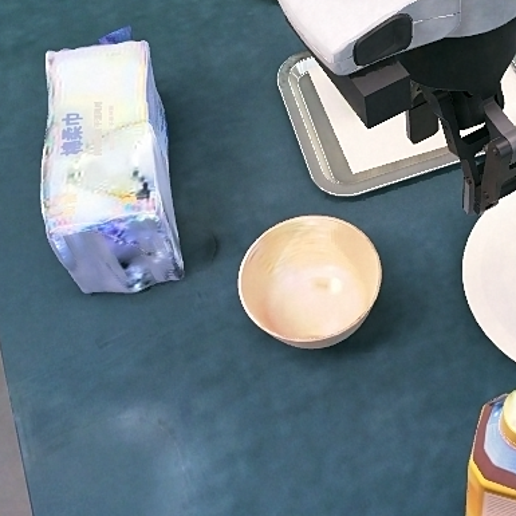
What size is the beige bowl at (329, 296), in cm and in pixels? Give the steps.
Physical span ≈ 11.5 cm
Opposite edges: (249, 249), (369, 309)
Apparent span = √((369 − 249)² + (309 − 249)²) = 134 px
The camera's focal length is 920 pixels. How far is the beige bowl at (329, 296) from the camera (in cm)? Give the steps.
Distance from the camera = focal length × physical span ÷ apparent span = 920 × 11.5 ÷ 134 = 79.0 cm
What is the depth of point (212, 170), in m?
0.91
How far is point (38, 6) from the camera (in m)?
1.06
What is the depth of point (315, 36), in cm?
42.9
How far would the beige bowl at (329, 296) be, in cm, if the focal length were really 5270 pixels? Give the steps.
Distance from the camera = focal length × physical span ÷ apparent span = 5270 × 11.5 ÷ 134 = 452.3 cm
